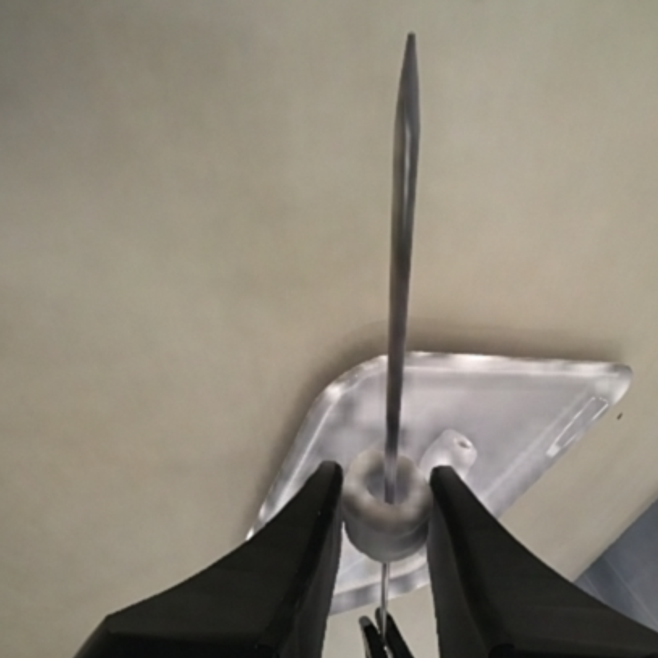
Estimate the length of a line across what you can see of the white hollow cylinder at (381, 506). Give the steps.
Real size ≈ 1.9 cm
Edges: (341, 499), (431, 515)
Size in the image = √((431 - 341)² + (515 - 499)²) = 91 px
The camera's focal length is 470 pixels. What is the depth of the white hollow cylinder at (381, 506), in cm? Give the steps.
Distance from the camera = focal length × real size / size in the image = 470 × 1.9 / 91 = 9.8 cm
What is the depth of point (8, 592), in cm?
19.2
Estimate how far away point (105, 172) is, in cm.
9.9
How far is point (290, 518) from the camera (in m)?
0.085
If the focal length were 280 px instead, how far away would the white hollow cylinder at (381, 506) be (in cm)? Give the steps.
Distance from the camera = focal length × real size / size in the image = 280 × 1.9 / 91 = 5.8 cm
